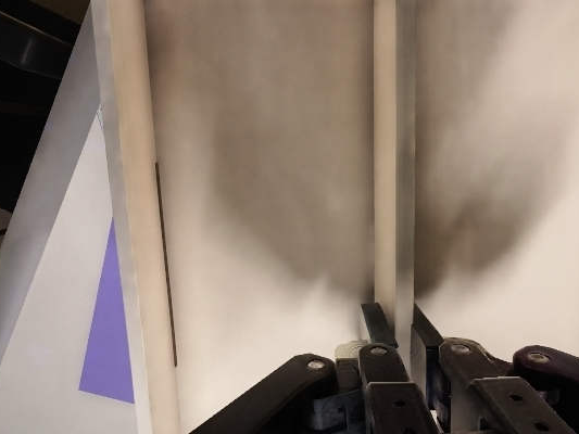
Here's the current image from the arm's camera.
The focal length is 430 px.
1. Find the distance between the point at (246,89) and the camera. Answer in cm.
The distance from the camera to the point at (246,89) is 15.4 centimetres.
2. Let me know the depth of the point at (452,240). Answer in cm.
The distance between the lens and the point at (452,240) is 16.2 centimetres.
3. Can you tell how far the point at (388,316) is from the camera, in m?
From where the picture was taken, the point at (388,316) is about 0.149 metres away.
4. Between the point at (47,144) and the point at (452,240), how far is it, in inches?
From the point at (452,240) to the point at (47,144) it is 9.4 inches.
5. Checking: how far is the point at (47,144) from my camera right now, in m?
The z-distance from the camera to the point at (47,144) is 0.266 metres.
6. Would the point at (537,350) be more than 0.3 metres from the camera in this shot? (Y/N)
N
